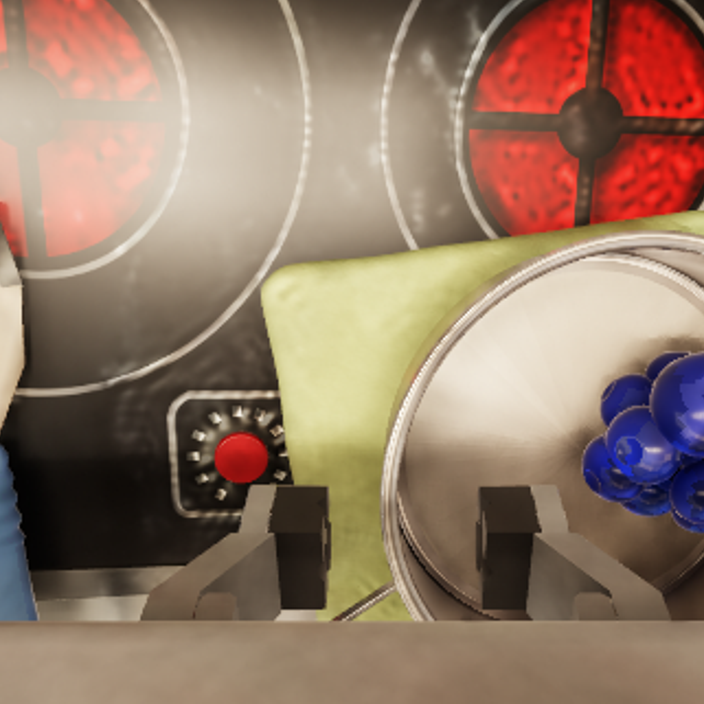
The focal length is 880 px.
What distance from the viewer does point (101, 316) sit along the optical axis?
187 mm

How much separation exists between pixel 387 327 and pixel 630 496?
6.2cm

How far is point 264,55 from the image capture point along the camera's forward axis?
0.179 m

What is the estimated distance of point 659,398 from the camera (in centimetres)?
16.8

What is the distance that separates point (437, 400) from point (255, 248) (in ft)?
0.165

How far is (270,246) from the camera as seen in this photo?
0.187 metres

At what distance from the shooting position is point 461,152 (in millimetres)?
187

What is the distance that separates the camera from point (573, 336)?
19.2 centimetres

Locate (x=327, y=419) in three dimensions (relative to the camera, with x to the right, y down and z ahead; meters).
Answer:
(-0.005, 0.015, 0.191)

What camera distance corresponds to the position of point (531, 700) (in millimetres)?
102

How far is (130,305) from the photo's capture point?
7.35 inches

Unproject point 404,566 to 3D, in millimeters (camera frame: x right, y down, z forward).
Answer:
(10, 42, 168)

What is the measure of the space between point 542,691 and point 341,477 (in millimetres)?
95

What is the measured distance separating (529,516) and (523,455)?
0.045m

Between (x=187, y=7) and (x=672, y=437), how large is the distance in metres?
0.124

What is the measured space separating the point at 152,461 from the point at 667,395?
11.0 cm

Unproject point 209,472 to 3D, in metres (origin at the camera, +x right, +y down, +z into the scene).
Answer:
(-0.032, 0.027, 0.196)

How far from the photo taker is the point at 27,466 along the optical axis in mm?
192
